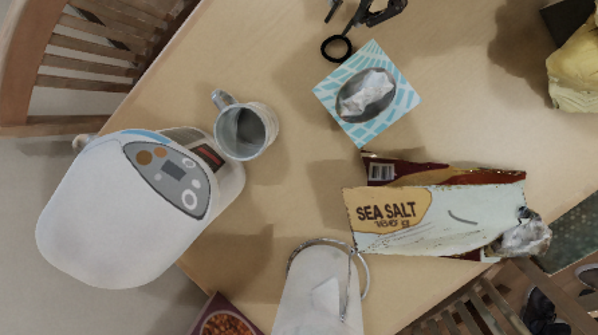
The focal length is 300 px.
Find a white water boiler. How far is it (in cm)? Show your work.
Location: (137, 235)
Edges: (72, 142), (185, 250)
Span in pixels = sqrt((185 - 72)^2 + (250 - 142)^2) = 156 px
Real span: about 21.9 cm
Depth = focal length * real span / span in pixels = 300 * 21.9 / 156 = 42.1 cm
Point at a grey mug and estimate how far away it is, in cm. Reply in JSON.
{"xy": [255, 127], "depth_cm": 59.7}
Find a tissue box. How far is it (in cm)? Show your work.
Location: (377, 99)
Edges: (335, 119), (398, 69)
Span in pixels = sqrt((398 - 335)^2 + (119 - 69)^2) = 80 px
Real span: about 11.1 cm
Depth = focal length * real span / span in pixels = 300 * 11.1 / 80 = 41.6 cm
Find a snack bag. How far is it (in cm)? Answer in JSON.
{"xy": [456, 208], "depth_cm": 44.1}
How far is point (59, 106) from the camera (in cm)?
83.9
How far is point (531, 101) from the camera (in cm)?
52.0
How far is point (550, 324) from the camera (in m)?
1.322
